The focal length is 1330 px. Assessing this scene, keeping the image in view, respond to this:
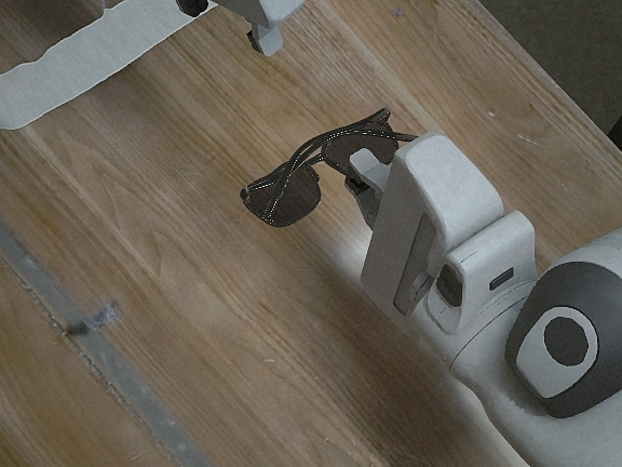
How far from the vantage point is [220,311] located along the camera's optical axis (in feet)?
3.790

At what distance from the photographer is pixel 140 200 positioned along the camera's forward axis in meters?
1.178

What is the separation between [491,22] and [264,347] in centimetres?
36.6

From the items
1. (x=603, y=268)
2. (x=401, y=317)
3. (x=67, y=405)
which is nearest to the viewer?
(x=603, y=268)

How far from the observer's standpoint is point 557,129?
119.6 cm

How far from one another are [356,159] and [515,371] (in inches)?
8.21

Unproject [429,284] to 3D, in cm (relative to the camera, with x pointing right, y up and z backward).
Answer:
(8.3, -3.6, -92.6)

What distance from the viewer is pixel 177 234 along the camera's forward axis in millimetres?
1171

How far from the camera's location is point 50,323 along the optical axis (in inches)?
45.34

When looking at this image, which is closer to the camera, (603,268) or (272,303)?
(603,268)

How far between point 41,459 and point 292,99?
1.262 feet

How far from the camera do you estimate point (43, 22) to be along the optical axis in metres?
1.217

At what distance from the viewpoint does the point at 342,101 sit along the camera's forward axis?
1201 millimetres

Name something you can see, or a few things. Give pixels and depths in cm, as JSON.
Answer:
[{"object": "folded glasses", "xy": [302, 196], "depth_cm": 97.7}, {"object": "white bandage", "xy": [73, 74], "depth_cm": 120.3}]

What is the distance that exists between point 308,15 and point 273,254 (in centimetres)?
22.7

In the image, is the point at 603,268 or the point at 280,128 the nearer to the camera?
the point at 603,268

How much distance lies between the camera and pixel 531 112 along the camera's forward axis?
1.200 meters

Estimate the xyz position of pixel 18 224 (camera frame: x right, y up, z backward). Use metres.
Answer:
(-0.258, 0.008, -1.172)
